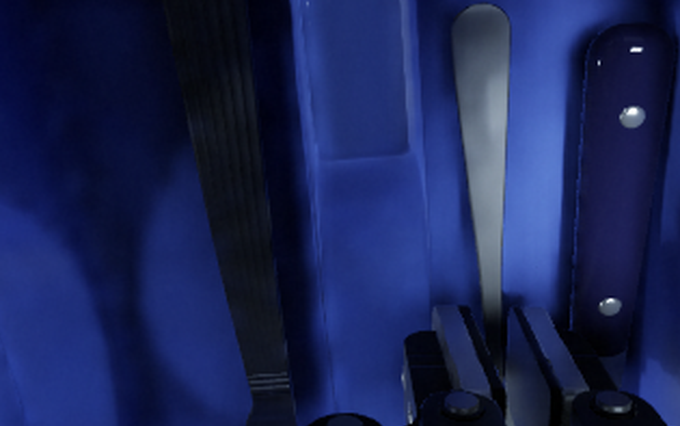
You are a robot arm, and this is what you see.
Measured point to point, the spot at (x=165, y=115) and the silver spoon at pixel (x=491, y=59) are 6.1cm apart.
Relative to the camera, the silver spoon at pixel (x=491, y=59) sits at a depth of 13.8cm.
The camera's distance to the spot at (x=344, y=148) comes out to 10.3cm.
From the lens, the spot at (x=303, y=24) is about 9.6cm away.
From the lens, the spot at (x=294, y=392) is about 18.1cm away.
